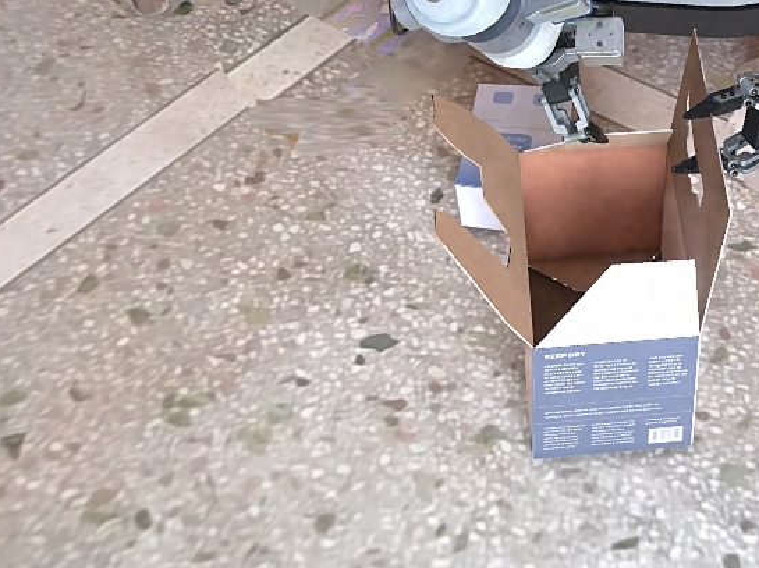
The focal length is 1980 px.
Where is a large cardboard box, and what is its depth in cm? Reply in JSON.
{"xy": [628, 351], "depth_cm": 184.4}
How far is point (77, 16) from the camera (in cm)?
246.9
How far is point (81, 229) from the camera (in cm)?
216.6
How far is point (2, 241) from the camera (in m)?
2.147
